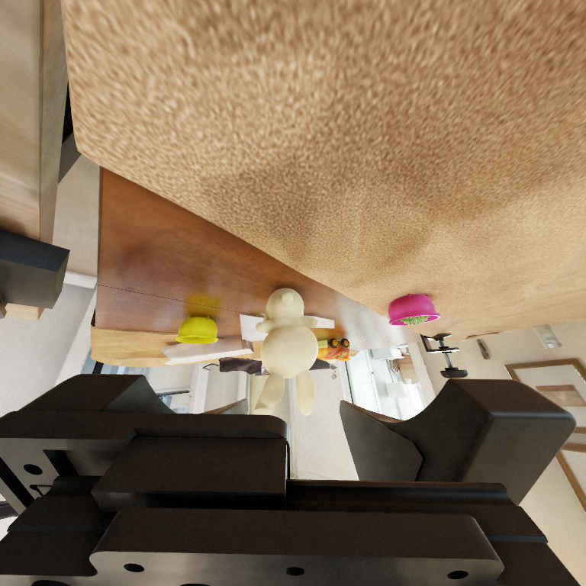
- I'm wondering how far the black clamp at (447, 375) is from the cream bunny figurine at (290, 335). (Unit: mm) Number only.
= 390
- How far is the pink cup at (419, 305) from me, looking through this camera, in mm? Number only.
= 224
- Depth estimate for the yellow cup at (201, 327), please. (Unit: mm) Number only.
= 265
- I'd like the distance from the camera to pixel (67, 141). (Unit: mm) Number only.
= 241
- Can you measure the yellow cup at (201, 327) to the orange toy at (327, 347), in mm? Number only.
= 375
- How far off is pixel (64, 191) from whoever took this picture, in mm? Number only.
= 824
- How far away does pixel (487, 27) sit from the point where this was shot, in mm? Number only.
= 53
